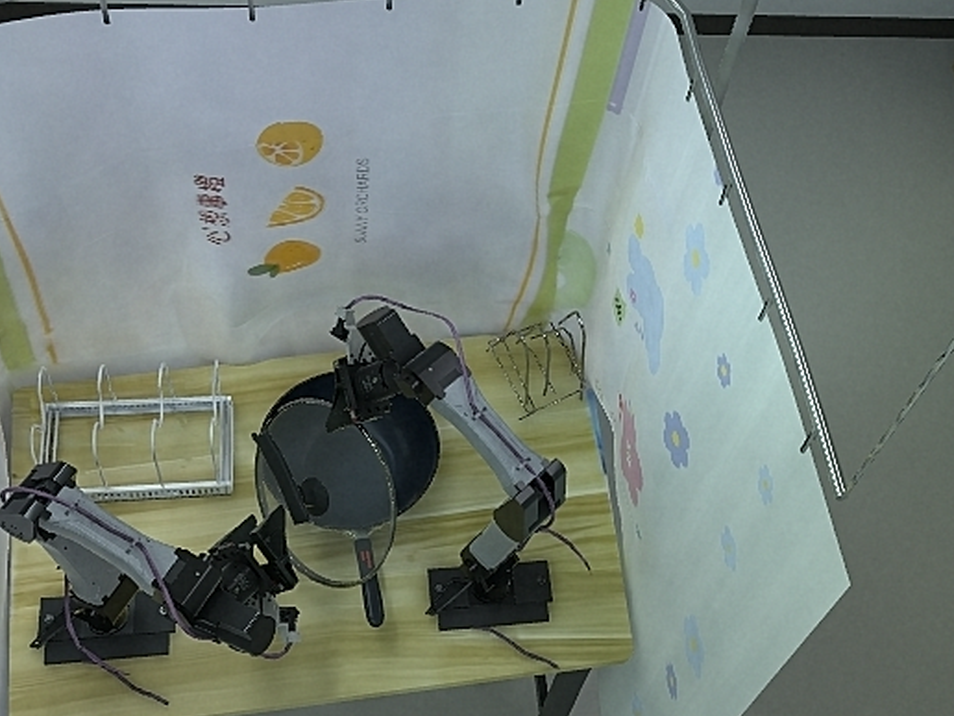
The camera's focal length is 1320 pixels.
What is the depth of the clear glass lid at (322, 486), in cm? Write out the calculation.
Physical size: about 30.5 cm
Edges: (282, 407), (368, 578)
Size in the image = sqrt((368 - 282)^2 + (578 - 407)^2) = 191 px
Distance from the camera = focal length * physical size / size in the image = 1320 * 30.5 / 191 = 210.8 cm
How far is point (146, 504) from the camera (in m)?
2.25
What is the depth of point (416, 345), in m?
1.92
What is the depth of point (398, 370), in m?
1.91
